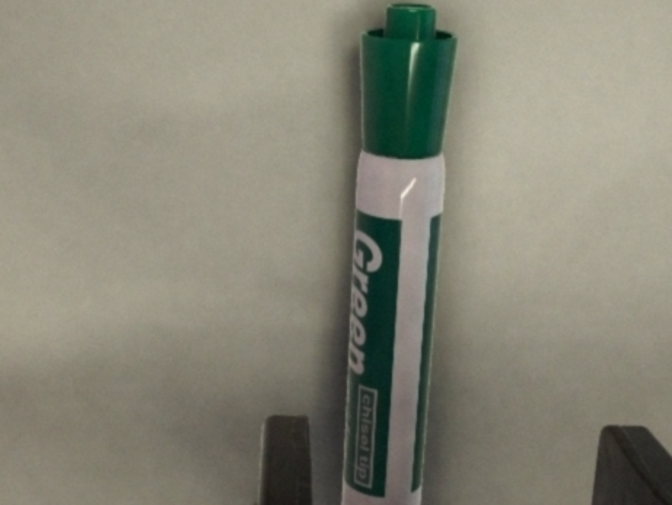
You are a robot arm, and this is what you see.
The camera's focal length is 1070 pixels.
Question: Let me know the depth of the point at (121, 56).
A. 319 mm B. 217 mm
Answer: B.

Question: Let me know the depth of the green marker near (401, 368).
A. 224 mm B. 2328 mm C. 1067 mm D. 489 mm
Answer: A.

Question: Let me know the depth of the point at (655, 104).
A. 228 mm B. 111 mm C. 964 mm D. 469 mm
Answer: A.

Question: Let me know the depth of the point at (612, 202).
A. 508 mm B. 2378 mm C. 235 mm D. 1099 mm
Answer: C.

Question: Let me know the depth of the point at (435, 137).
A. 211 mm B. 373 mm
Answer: A.

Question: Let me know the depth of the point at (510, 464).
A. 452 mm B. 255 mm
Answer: B.

